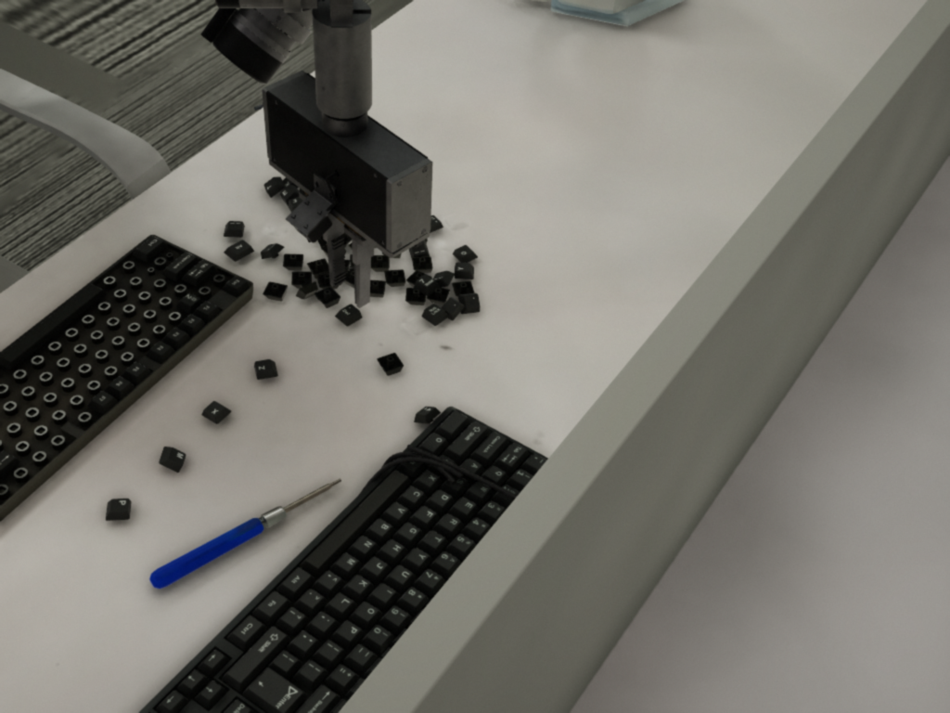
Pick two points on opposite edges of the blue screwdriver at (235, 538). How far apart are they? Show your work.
Physical size ≈ 15.9 cm
Opposite edges: (151, 583), (331, 488)
Size in pixels = √((331 − 151)² + (583 − 488)²) = 204 px
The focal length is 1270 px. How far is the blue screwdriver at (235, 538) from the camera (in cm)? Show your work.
Depth = focal length × physical size / size in pixels = 1270 × 15.9 / 204 = 99.0 cm
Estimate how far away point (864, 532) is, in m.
1.03
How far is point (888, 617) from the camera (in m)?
0.97
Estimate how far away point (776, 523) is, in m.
1.03
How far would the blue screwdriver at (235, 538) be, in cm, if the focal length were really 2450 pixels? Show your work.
Depth = focal length × physical size / size in pixels = 2450 × 15.9 / 204 = 191.0 cm
